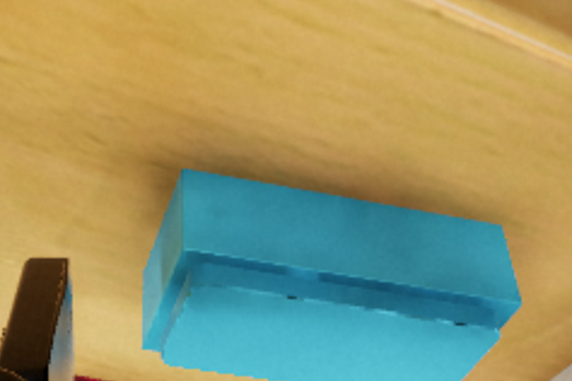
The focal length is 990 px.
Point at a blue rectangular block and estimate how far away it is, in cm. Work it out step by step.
Location: (310, 249)
Edges: (147, 261), (504, 325)
Span in pixels = sqrt((504 - 147)**2 + (325 - 261)**2) = 363 px
True span ~ 6.6 cm
Distance from the camera = focal length * true span / span in pixels = 990 * 6.6 / 363 = 18.0 cm
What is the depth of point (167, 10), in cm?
15.2
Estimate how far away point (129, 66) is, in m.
0.16
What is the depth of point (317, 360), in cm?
18.6
